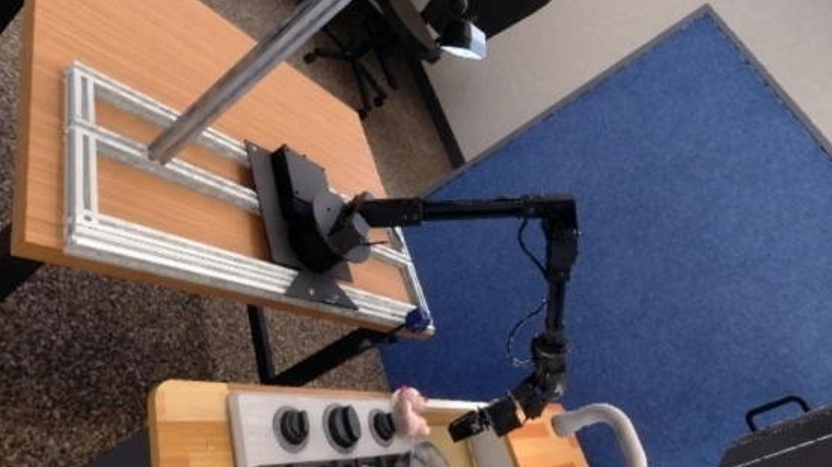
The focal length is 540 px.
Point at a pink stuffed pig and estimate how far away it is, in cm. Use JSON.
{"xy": [410, 415], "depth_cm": 72.0}
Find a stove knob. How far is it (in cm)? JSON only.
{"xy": [341, 430], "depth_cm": 60.8}
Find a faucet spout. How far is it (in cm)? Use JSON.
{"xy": [636, 461], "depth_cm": 73.7}
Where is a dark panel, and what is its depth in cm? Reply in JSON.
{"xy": [789, 422], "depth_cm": 80.4}
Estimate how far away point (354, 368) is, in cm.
164.9
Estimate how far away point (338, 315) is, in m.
0.78
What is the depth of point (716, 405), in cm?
121.0
